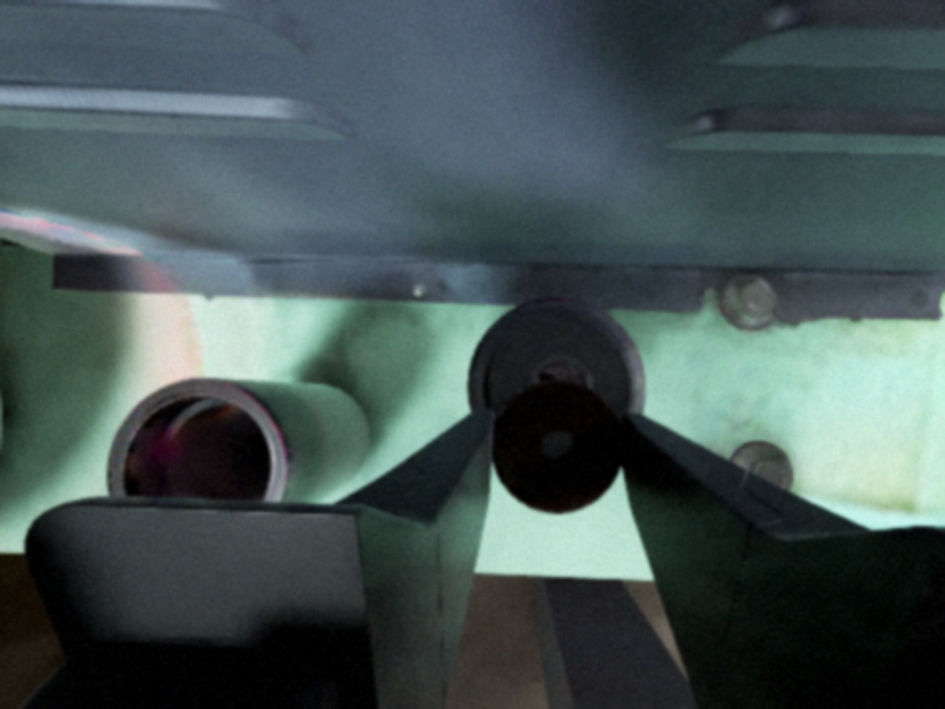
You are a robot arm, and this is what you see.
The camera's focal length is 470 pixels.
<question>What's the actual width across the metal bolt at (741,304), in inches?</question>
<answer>1.1 in wide.</answer>
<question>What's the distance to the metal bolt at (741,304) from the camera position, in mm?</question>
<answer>It's roughly 221 mm from the lens.</answer>
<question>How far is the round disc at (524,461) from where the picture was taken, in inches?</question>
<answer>That's 4.2 in.</answer>
